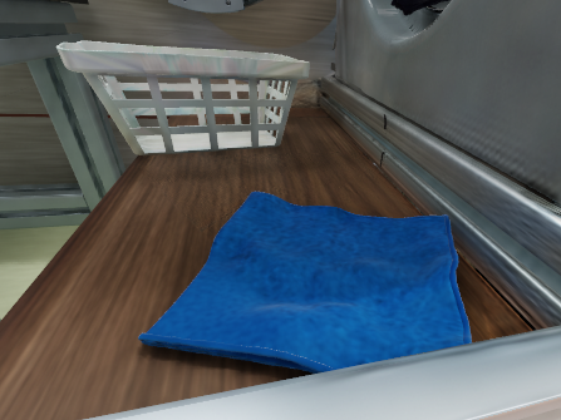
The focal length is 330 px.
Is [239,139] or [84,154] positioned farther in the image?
[84,154]

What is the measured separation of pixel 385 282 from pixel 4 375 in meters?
0.116

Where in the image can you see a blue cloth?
(316,256)

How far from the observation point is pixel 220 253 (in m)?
0.145

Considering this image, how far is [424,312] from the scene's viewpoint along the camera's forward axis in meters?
0.101

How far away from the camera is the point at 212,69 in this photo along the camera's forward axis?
0.251 metres

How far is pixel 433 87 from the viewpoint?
7.39 inches

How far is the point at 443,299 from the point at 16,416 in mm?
123

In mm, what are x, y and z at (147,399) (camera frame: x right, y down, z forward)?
(-34, 51, 92)

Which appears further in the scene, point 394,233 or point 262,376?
point 394,233

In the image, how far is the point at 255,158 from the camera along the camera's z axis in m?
0.276

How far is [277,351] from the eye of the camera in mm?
91

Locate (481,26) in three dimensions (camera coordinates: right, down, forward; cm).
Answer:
(9.1, -8.0, 14.5)

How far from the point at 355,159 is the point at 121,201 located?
0.163 m

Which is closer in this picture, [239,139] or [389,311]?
[389,311]

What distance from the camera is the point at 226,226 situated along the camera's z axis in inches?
6.19

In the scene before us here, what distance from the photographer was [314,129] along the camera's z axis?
36.0 centimetres

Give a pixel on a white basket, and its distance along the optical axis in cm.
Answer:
[101,55], 23.6 cm

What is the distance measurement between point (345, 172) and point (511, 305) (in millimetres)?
155
